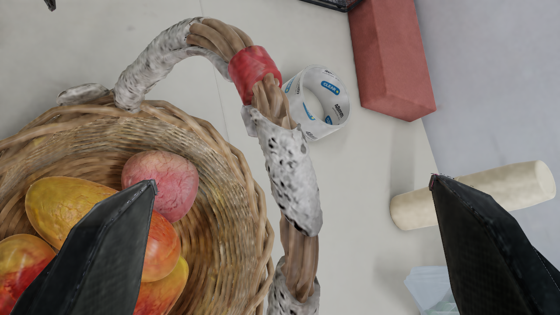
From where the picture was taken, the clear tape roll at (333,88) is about 51.3 cm away.
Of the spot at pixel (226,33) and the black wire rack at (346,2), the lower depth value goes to the spot at pixel (226,33).
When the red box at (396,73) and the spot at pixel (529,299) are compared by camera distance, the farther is the red box at (396,73).
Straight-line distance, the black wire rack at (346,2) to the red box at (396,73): 14.8 cm.
